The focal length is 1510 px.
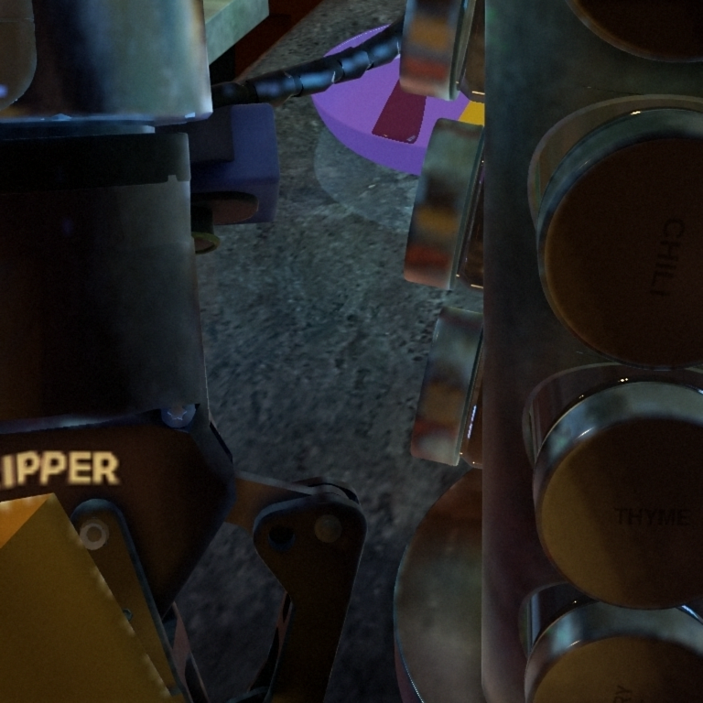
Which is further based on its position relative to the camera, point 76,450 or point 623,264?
point 76,450

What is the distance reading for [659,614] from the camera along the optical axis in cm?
32.0

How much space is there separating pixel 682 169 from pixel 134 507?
0.433 feet

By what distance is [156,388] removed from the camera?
298 millimetres

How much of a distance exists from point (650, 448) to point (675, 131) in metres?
0.064

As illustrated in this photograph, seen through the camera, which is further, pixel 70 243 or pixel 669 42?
pixel 70 243

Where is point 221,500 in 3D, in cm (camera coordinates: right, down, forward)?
(-2.7, 3.1, 31.6)

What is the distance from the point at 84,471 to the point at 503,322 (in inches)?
3.65

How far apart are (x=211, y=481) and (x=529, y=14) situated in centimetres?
11.4

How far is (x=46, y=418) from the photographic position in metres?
0.284

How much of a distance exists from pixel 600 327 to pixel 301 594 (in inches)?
3.58

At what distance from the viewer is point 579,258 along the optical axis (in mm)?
262

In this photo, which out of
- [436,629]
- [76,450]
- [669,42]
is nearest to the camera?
[669,42]

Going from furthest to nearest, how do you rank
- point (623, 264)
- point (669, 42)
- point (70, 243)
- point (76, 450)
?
point (76, 450)
point (70, 243)
point (623, 264)
point (669, 42)

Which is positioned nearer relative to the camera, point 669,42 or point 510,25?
point 669,42

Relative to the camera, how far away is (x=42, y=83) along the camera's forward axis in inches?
10.67

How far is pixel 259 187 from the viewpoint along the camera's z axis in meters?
0.382

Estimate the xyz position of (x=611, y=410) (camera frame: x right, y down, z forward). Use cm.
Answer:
(4.9, 1.1, 28.7)

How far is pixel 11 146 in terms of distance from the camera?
27.7cm

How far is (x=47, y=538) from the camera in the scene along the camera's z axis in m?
0.151

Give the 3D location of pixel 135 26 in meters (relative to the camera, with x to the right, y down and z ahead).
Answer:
(-0.040, -0.060, 0.281)

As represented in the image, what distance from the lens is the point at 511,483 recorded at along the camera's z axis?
1.112 feet

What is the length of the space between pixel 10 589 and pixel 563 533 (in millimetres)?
166
